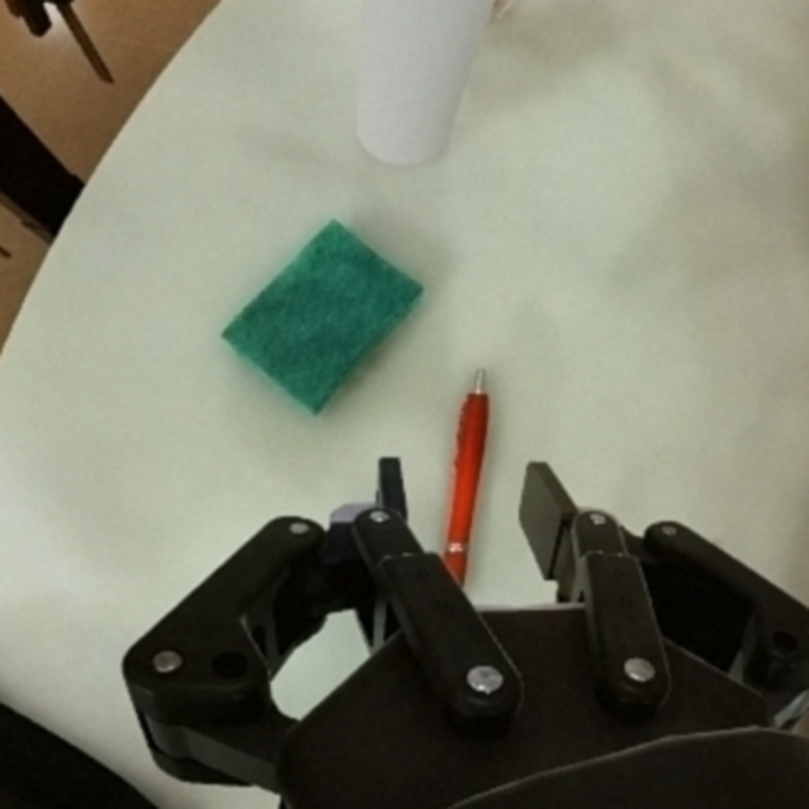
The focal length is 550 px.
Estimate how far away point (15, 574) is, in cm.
25.3
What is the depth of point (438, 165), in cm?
27.7
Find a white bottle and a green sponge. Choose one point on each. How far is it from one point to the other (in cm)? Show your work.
White bottle: at (431, 18), depth ~ 15.8 cm
Green sponge: at (320, 298), depth ~ 24.9 cm
Difference across the image ~ 10.0 cm
Depth difference = 24.9 - 15.8 = 9.1 cm
Total distance = sqrt(difference across the image**2 + depth difference**2) = sqrt(10.0**2 + 9.1**2) = 13.5 cm
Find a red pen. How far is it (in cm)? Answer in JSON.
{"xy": [468, 473], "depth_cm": 25.8}
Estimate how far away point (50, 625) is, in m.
0.25
